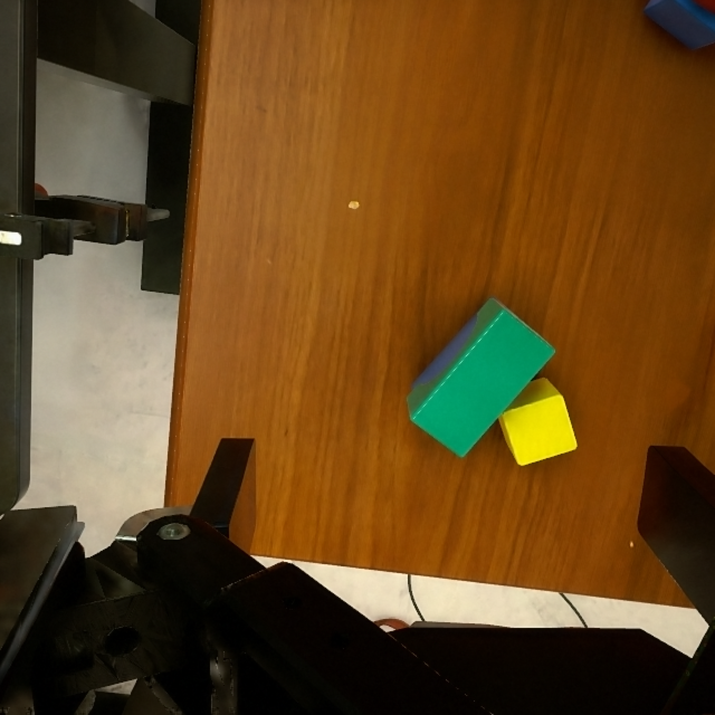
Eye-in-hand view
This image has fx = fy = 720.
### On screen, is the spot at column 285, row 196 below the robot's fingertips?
No.

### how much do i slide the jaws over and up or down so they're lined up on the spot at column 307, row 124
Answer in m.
Lining up the fingers on the spot at column 307, row 124 means moving them 0.038 m left and 0.078 m up.

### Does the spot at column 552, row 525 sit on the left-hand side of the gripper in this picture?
No.

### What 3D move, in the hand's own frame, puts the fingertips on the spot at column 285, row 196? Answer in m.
Measured from the fingertips in the gripper frame, the spot at column 285, row 196 lies 0.049 m left, 0.046 m up and 0.185 m forward.

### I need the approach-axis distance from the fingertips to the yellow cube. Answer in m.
Only counting the approach direction, the yellow cube is forward of the fingertip plane by 0.148 m.

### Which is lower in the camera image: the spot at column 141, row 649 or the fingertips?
The spot at column 141, row 649 is lower in the camera image.

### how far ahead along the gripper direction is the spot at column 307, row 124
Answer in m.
In the gripper's forward direction, the gap from the tips to the spot at column 307, row 124 measures 0.186 m.

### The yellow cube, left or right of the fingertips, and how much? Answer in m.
The sideways correction needed to align the end effector with the yellow cube is 0.065 m right.

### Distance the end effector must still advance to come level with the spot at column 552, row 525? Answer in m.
Along where the gripper points, the separation between its tips and the spot at column 552, row 525 is 0.175 m.

